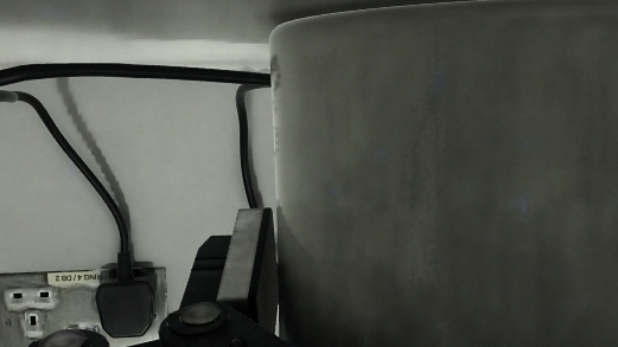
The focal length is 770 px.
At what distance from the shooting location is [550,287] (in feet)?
0.333

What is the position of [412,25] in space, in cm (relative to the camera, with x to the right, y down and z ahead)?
(1.4, -2.0, 10.2)

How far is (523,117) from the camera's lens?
9.9 centimetres

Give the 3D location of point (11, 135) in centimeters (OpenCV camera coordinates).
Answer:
(-24.4, -3.1, 62.9)

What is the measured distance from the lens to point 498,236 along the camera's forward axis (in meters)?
0.102

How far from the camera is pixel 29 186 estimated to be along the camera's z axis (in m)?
0.635

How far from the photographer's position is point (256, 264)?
127 millimetres

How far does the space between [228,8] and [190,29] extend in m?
0.040

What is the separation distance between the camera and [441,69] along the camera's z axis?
101 millimetres

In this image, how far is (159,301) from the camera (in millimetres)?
650

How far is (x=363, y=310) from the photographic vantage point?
0.112 metres

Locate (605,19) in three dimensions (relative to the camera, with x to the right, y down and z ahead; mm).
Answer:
(38, -20, 97)

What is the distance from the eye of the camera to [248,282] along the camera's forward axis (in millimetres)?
122

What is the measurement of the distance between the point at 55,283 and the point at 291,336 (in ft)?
1.835

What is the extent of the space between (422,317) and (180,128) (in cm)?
54.6
